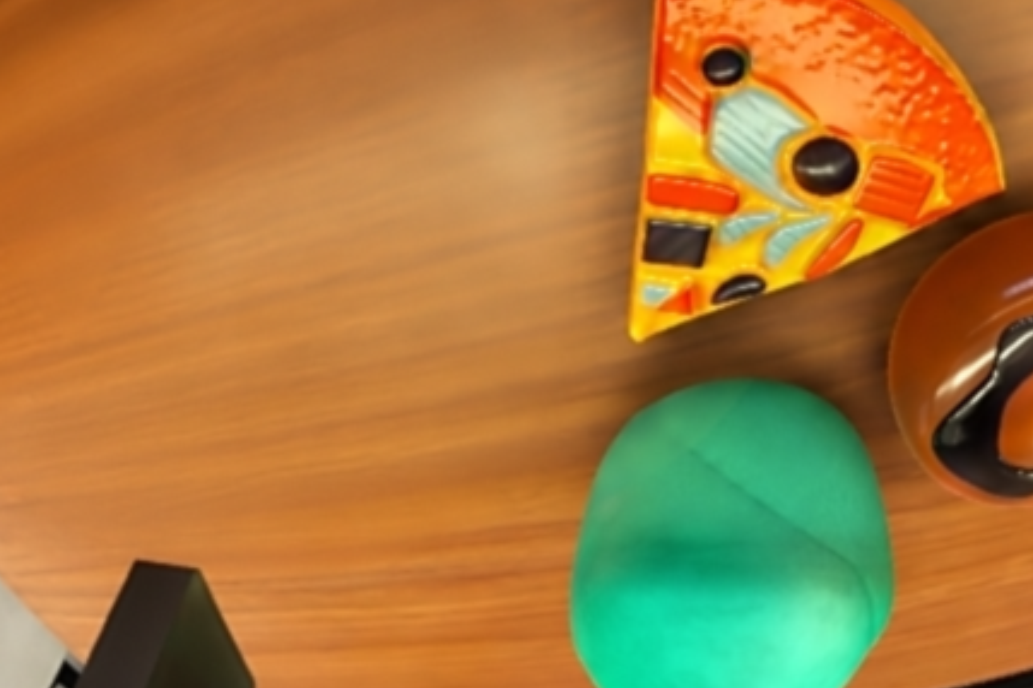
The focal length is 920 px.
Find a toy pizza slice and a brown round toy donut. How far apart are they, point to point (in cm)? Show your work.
Toy pizza slice: at (781, 39), depth ~ 12.9 cm
Brown round toy donut: at (1000, 395), depth ~ 14.6 cm
Gap in the image plane ~ 6.9 cm
Depth gap = 14.6 - 12.9 = 1.7 cm
Distance = sqrt(gap in the image plane**2 + depth gap**2) = sqrt(6.9**2 + 1.7**2) = 7.1 cm
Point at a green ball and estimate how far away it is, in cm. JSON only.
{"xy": [769, 612], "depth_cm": 13.5}
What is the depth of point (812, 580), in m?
0.137
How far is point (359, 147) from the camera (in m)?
0.158
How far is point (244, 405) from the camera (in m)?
0.192
